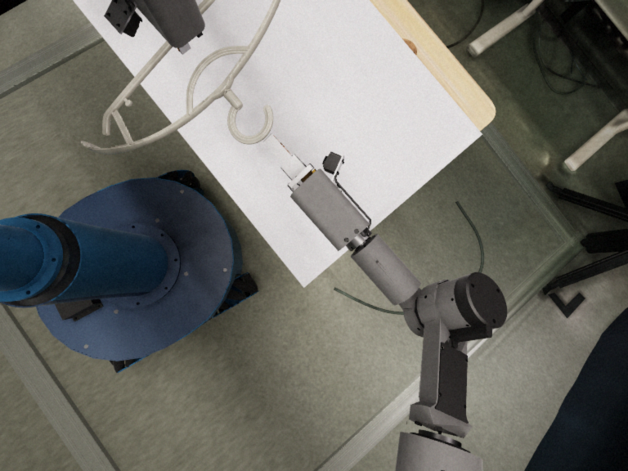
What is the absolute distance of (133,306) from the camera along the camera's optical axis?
33.05 inches

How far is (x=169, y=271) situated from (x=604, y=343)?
178.1 cm

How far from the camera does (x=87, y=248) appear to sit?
522 mm

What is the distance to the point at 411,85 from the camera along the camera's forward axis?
61.3cm

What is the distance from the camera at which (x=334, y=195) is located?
0.313m

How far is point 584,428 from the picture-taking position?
1.114 meters

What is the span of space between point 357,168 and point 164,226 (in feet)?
2.089

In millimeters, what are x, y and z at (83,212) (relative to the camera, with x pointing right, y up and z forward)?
(-690, 70, 865)

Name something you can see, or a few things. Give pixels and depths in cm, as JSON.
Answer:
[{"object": "plastic hanger", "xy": [138, 78], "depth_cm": 39.4}]

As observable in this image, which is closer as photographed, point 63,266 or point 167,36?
point 167,36

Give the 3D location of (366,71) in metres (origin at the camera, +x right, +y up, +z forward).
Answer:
(0.110, 0.343, 0.605)

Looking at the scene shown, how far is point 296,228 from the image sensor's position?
546 mm

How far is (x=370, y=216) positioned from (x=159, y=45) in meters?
0.529

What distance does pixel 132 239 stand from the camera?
2.333ft

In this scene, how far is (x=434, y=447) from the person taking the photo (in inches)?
9.68

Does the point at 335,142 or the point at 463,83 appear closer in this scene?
the point at 335,142

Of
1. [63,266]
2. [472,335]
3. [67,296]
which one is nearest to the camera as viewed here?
[472,335]

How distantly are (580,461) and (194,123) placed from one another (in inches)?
65.30
